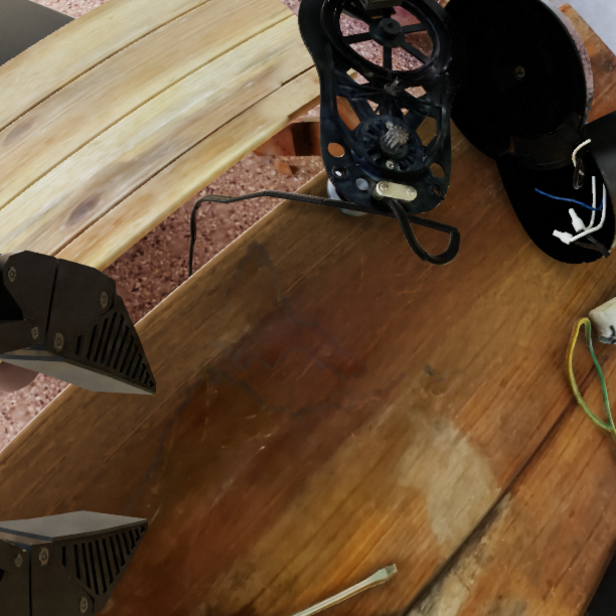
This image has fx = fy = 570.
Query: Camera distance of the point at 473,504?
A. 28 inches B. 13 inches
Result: B. 13 inches
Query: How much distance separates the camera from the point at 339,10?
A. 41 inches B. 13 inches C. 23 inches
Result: B. 13 inches
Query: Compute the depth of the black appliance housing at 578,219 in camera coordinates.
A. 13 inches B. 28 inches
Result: A. 13 inches
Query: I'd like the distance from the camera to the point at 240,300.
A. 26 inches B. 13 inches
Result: B. 13 inches
